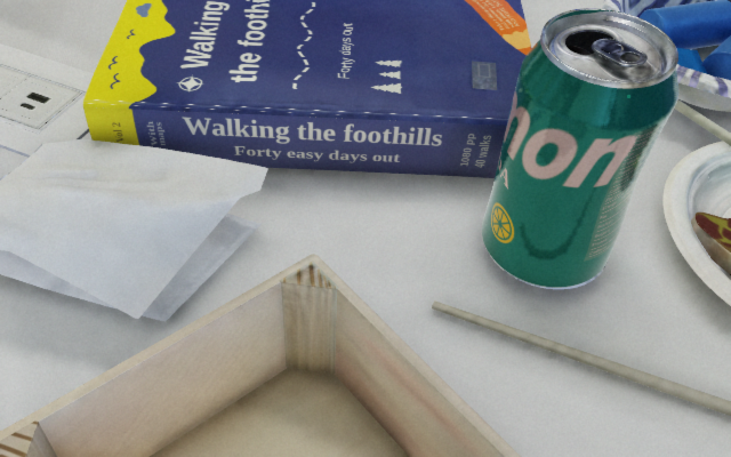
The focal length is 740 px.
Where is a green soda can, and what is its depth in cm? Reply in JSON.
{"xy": [589, 157], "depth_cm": 29.4}
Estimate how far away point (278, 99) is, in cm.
38.6
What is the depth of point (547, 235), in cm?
32.9
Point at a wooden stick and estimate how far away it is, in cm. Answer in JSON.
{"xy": [697, 117], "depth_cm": 43.4}
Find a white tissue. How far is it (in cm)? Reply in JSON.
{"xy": [119, 250], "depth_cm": 32.1}
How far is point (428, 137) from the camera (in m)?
0.392
